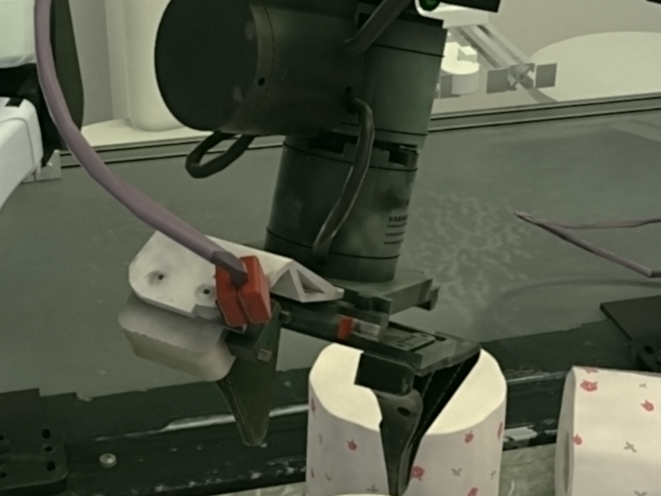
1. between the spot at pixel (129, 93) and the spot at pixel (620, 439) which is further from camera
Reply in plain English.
The more distant is the spot at pixel (129, 93).
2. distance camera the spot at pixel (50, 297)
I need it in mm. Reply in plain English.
Roughly 1050 mm from the viewpoint.
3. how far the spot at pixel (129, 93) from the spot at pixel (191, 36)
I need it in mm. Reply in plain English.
Looks like 1566 mm.
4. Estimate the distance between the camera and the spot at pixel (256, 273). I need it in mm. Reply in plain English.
Maybe 450 mm.
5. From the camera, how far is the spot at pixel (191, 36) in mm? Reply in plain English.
Maybe 484 mm.
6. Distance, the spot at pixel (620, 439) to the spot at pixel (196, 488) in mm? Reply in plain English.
Around 270 mm, point to point.
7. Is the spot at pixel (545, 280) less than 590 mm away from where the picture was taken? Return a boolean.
false
